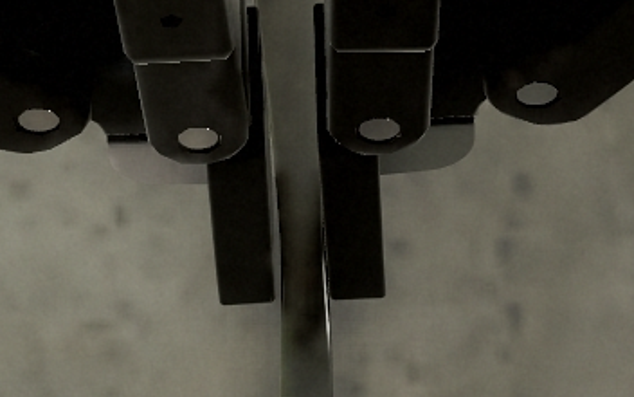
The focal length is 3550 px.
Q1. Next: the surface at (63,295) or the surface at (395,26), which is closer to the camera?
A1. The surface at (395,26) is nearer the lens.

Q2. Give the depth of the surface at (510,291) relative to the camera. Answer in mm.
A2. Roughly 477 mm from the viewpoint.

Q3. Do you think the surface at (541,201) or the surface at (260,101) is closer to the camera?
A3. The surface at (260,101) is nearer.

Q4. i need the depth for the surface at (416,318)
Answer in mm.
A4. Maybe 474 mm.

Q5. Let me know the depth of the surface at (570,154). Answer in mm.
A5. Approximately 491 mm.

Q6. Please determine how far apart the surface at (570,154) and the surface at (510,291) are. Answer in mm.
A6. Approximately 25 mm.

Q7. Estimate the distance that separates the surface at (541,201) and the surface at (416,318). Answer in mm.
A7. My estimate is 26 mm.

